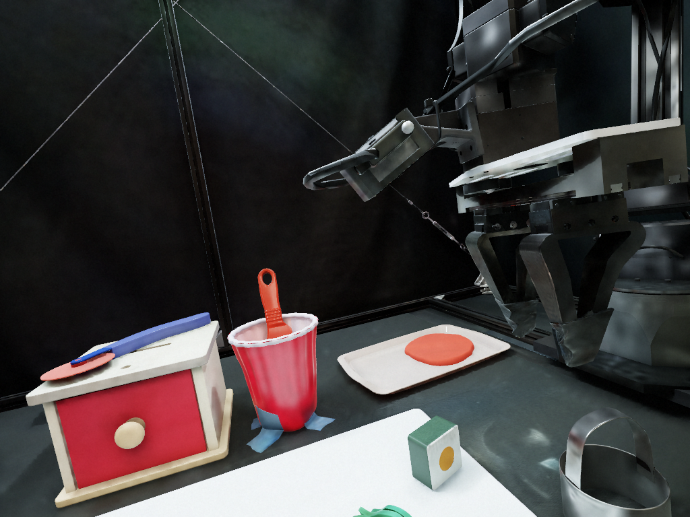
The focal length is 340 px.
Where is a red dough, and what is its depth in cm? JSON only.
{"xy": [438, 352], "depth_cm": 49.2}
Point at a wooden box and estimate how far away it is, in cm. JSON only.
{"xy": [139, 431], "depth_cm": 31.0}
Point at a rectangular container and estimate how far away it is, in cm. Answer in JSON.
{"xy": [382, 363], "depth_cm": 50.1}
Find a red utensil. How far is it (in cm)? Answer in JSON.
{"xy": [269, 293], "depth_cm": 44.4}
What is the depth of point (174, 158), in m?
0.619
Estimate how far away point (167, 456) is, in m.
0.336
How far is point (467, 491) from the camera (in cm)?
25.3
